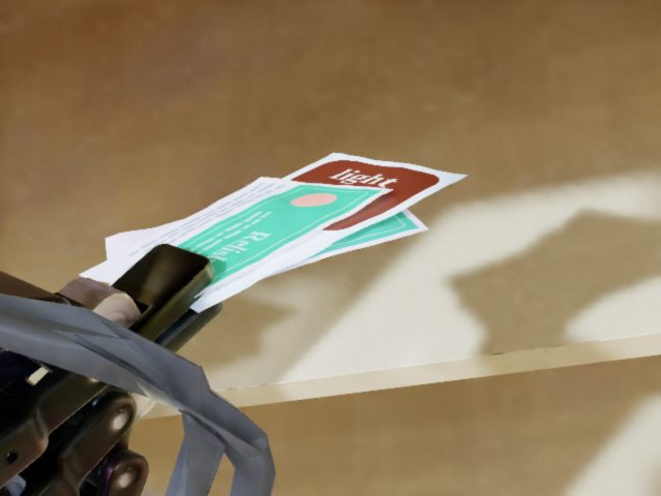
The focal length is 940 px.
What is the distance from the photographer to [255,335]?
1.408 ft

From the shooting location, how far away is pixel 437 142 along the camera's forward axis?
46.4 cm

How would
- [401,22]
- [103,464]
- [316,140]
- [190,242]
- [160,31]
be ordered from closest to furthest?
[103,464] → [190,242] → [316,140] → [401,22] → [160,31]

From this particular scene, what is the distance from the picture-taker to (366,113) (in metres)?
0.49

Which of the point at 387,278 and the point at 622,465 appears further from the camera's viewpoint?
the point at 622,465

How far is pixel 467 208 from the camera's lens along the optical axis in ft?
1.42

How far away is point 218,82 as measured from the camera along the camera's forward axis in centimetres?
55.4

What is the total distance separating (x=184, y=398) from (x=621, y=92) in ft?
1.21

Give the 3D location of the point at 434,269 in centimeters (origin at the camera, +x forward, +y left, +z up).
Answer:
(41.7, -4.6, -0.9)

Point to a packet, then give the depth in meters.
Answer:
(243, 223), 0.273 meters

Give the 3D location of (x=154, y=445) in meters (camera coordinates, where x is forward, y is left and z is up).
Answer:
(0.833, 0.157, -0.176)

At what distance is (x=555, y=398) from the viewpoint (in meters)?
0.73

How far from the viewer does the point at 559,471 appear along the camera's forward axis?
0.69 m

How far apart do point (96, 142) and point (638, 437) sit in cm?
43.9

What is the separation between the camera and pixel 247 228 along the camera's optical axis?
0.27 metres

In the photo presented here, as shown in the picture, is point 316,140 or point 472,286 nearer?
point 472,286

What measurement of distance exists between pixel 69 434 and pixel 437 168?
0.27 metres

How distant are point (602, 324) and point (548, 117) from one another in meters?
0.12
